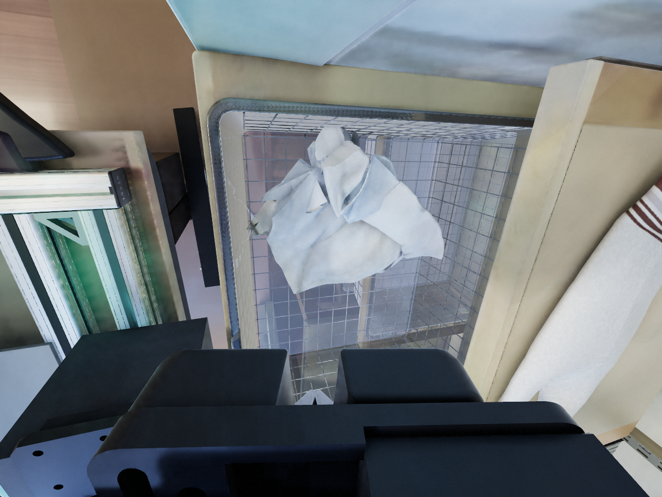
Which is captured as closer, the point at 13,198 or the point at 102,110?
the point at 13,198

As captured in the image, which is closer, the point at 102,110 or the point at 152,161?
the point at 152,161

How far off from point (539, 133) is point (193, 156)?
1012mm

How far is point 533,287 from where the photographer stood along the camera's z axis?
0.31 meters

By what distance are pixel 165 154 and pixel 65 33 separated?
0.45m

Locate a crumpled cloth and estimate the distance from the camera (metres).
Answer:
(311, 217), 0.442 metres

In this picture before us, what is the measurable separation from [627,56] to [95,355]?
750 mm

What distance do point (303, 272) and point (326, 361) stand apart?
9.00 inches

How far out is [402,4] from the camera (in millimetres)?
150

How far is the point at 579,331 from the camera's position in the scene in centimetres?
30.6

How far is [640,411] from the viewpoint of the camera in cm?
53.7

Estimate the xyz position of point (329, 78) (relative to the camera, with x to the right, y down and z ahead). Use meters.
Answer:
(-0.001, -0.172, 0.290)

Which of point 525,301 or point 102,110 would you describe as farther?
point 102,110

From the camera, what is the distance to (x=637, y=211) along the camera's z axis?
0.28 metres

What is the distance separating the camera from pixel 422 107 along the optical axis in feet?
1.07

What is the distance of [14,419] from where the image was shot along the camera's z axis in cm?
35.6

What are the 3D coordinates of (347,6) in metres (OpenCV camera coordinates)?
(0.009, -0.126, 0.149)

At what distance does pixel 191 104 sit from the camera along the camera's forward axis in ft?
3.33
